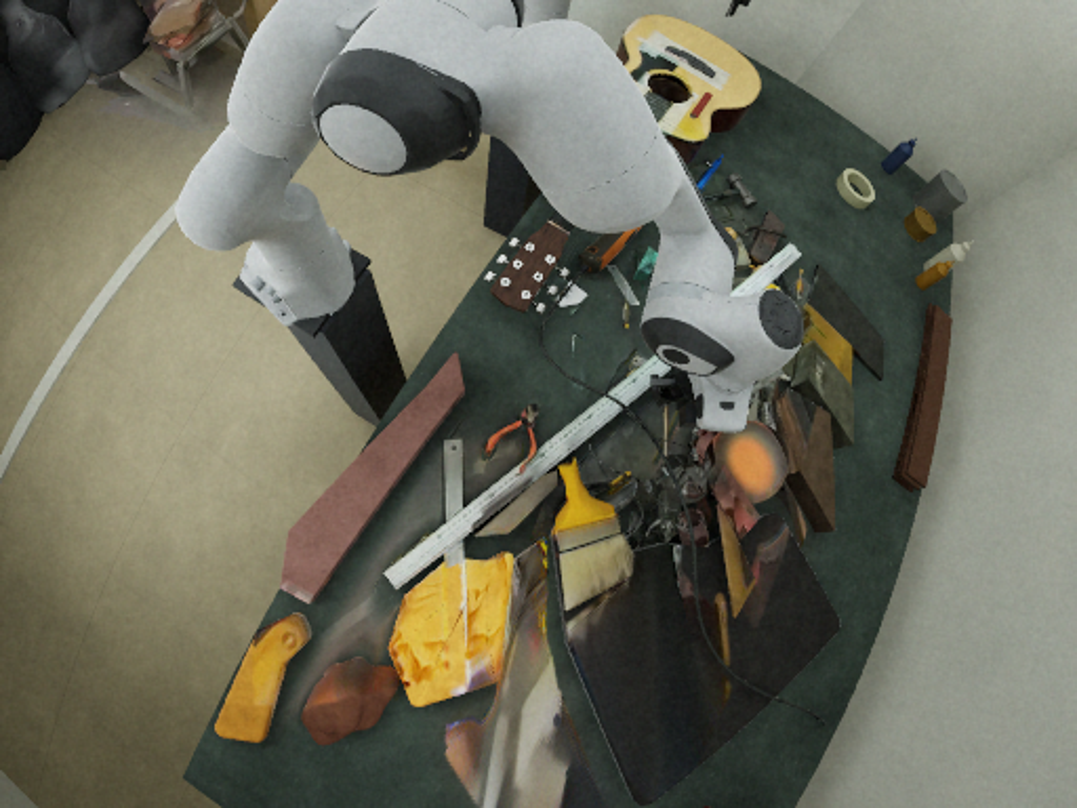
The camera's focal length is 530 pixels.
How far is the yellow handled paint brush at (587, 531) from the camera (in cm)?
76.6
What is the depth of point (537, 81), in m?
0.293
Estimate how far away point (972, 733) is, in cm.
54.9
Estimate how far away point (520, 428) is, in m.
0.831
